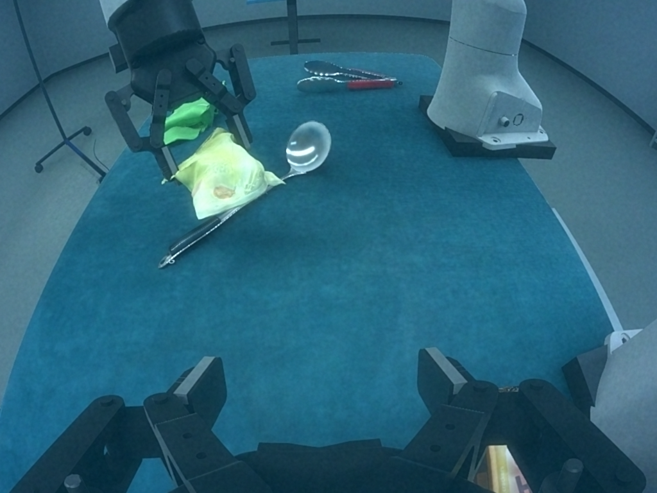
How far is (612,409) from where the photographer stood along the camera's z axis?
168 millimetres

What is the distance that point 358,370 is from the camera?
256 millimetres

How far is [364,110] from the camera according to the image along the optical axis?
557 millimetres

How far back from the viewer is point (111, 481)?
0.06 metres

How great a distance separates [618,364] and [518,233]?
0.662 feet

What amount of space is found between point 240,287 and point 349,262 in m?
0.11

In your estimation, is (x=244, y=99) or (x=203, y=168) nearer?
(x=203, y=168)

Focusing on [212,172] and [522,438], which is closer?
[522,438]

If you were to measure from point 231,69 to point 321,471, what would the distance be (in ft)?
1.06

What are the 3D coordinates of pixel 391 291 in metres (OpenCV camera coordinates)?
(0.059, 0.043, 0.307)

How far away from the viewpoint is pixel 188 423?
0.07 meters

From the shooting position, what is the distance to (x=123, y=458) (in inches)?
3.01

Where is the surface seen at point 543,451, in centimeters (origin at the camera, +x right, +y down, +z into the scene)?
(5.8, 5.5, 6.3)

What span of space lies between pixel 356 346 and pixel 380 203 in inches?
7.26

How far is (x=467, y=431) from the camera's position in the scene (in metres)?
0.06

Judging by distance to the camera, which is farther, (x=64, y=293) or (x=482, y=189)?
(x=482, y=189)

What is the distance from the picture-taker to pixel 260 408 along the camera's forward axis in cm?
23.5
